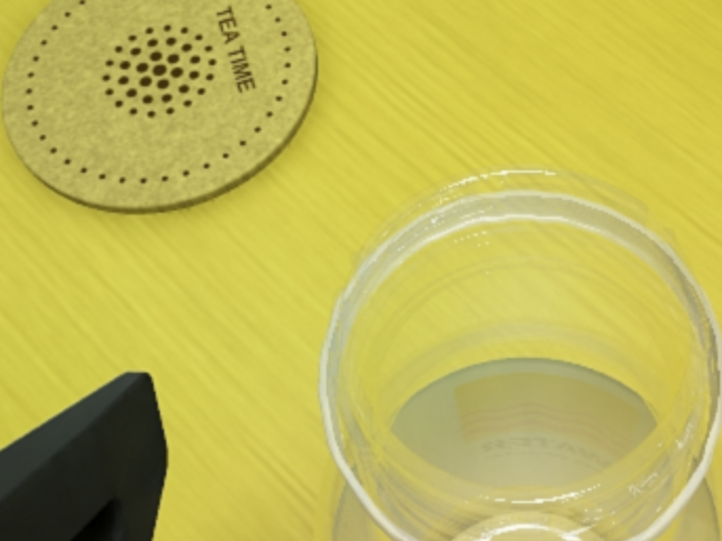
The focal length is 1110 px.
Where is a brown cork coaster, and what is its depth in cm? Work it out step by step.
Position in the image: (209, 55)
Edges: (6, 134), (311, 33)
Apparent size = √((311 − 6)² + (134 − 33)²) = 321 px
Physical size ≈ 9.4 cm
Depth = focal length × physical size ÷ apparent size = 1110 × 9.4 ÷ 321 = 32.5 cm
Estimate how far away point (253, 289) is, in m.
0.31
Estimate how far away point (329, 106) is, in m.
0.34
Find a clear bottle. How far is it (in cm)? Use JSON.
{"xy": [510, 451], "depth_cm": 23.4}
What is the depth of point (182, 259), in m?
0.31
